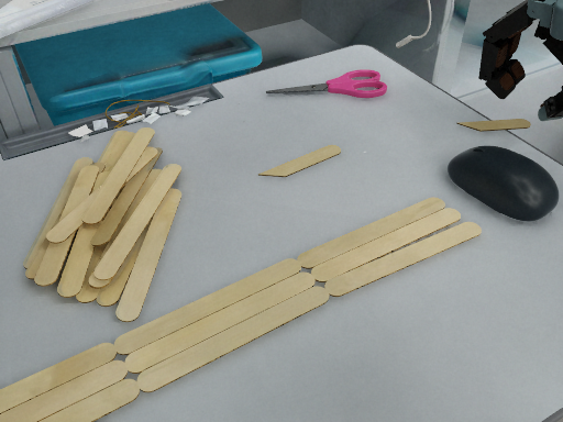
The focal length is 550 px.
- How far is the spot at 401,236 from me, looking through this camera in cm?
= 45.9
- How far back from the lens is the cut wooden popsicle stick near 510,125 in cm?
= 58.4
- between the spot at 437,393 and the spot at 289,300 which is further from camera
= spot at 289,300
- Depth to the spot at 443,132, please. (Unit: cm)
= 58.0
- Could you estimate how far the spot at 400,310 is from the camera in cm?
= 40.5
